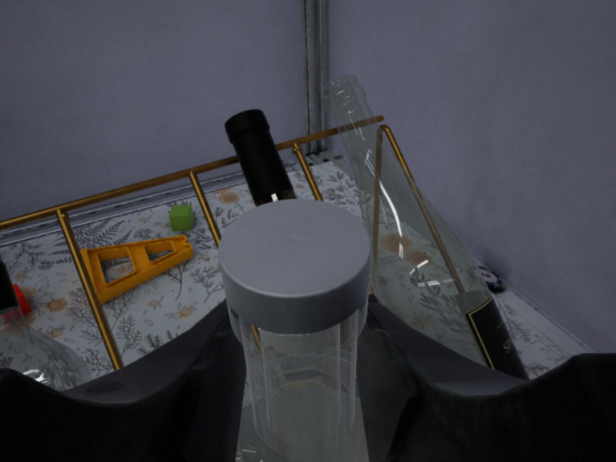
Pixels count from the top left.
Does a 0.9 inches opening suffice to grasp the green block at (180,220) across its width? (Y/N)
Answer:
N
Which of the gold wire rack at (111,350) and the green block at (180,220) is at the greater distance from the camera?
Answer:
green block
